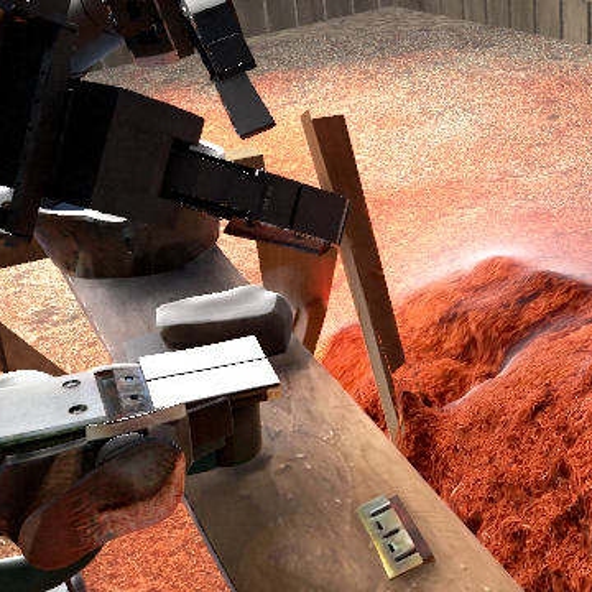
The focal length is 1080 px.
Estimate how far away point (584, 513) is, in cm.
140.2
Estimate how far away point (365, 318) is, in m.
1.807
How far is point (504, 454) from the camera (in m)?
1.604
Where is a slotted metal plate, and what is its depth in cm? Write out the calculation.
Location: (403, 548)
Opposite edges: (375, 544), (415, 524)
Size in pixels = √((415 - 375)² + (544 - 524)²) = 45 px
Real size ≈ 3.1 cm
Depth = focal length · real size / size in pixels = 1080 · 3.1 / 45 = 74.4 cm
